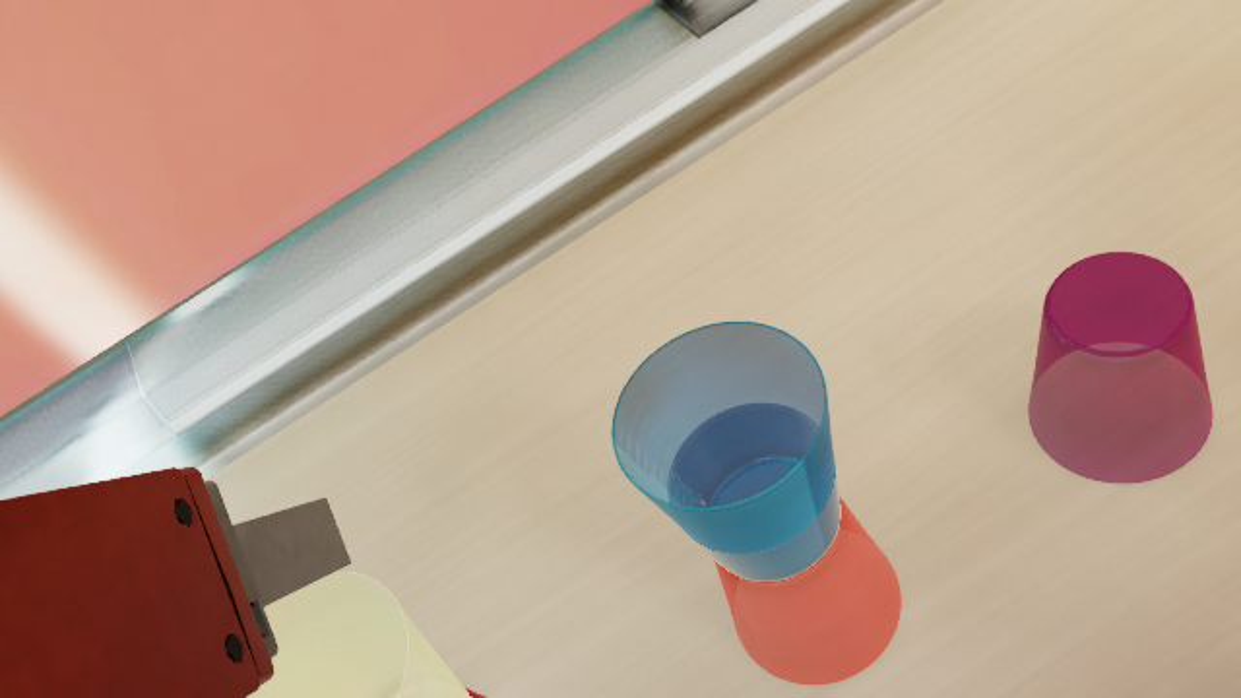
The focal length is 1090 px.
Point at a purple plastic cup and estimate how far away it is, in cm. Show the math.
Pixel: (1086, 396)
Endpoints: (1120, 252), (1120, 482)
Size in pixels = 482 - 252 = 230 px
Physical size ~ 10.2 cm
Distance = focal length * physical size / size in pixels = 1090 * 10.2 / 230 = 48.3 cm
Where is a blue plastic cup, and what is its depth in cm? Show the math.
Pixel: (733, 444)
Endpoints: (651, 353), (839, 527)
Size in pixels = sqrt((839 - 651)**2 + (527 - 353)**2) = 256 px
Physical size ~ 9.7 cm
Distance = focal length * physical size / size in pixels = 1090 * 9.7 / 256 = 41.3 cm
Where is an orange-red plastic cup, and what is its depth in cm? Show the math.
Pixel: (840, 603)
Endpoints: (740, 640), (889, 564)
Size in pixels = sqrt((889 - 740)**2 + (640 - 564)**2) = 167 px
Physical size ~ 7.3 cm
Distance = focal length * physical size / size in pixels = 1090 * 7.3 / 167 = 47.6 cm
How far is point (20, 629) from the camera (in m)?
0.146
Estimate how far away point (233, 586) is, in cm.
19.8
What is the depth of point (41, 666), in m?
0.147
